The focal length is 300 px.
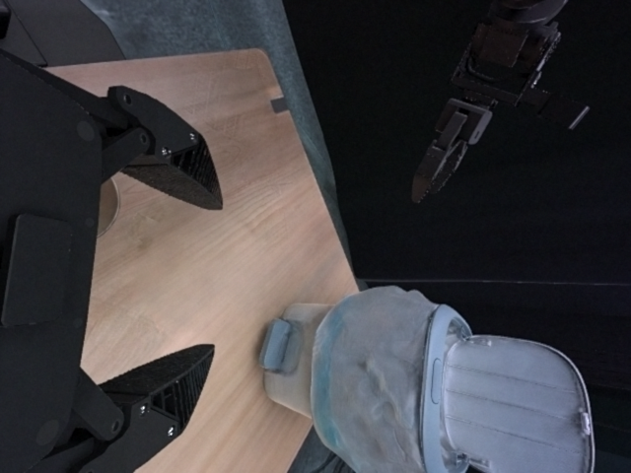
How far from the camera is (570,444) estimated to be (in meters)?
0.342

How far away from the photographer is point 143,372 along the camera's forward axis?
13.3 centimetres

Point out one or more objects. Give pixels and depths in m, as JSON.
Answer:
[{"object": "whitish container", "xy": [363, 321], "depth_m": 0.365}]

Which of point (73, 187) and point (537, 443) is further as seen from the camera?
point (537, 443)

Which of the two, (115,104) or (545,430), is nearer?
(115,104)

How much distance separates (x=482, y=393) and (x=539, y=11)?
0.490m

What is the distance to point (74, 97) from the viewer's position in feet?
0.288

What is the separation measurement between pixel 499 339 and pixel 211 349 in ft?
1.353

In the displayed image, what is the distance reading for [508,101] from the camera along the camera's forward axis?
0.403 m

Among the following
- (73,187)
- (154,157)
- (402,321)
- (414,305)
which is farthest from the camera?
(414,305)

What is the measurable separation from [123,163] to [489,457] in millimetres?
489

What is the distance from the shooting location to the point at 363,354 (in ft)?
1.135

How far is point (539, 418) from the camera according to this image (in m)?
0.364

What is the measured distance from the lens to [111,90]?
9.8cm

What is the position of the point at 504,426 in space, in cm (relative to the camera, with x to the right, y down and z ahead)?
(23.9, 24.0, 37.5)

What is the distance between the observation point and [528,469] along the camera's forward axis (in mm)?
348

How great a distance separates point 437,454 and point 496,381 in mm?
167

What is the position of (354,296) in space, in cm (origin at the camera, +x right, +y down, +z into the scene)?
(5.4, 8.2, 41.0)
